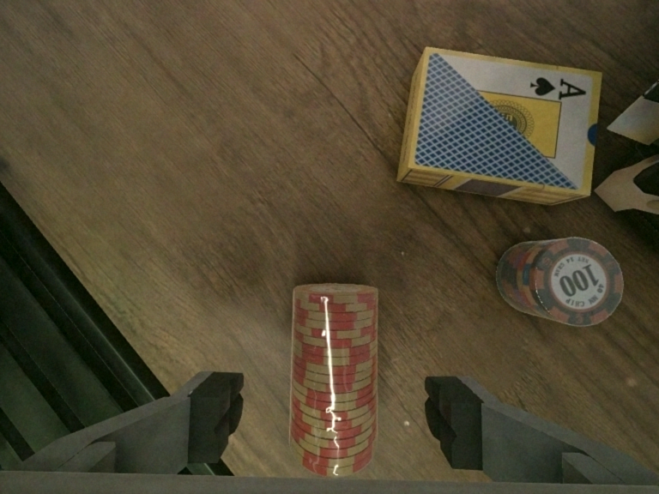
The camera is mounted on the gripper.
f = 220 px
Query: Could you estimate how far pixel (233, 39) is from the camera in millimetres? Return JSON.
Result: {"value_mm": 135}
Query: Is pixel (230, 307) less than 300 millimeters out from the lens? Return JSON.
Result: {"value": true}
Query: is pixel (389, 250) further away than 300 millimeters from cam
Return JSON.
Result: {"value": false}
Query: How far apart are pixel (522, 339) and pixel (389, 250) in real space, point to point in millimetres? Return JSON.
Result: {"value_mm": 89}
